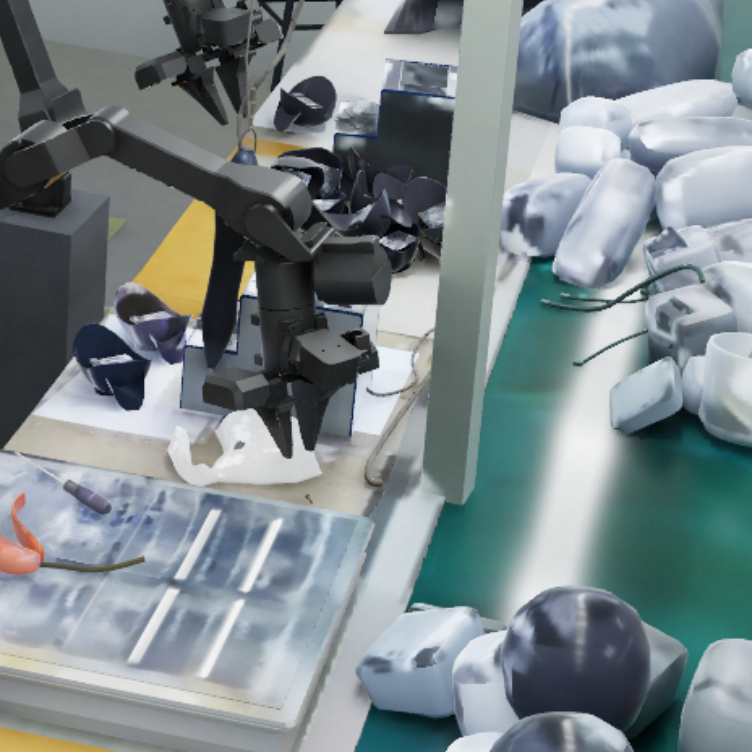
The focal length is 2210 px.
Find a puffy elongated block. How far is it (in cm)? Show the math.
Position in the image: (624, 182)
Endpoints: (577, 210), (638, 241)
Size in the image = √((638 - 577)² + (241 - 210)²) = 68 px
Physical size ≈ 8.8 cm
Distance = focal length · physical size / size in the image = 2210 · 8.8 / 68 = 286.0 cm
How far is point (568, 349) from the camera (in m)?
2.619
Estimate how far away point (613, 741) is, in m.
1.653
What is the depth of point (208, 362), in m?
2.316
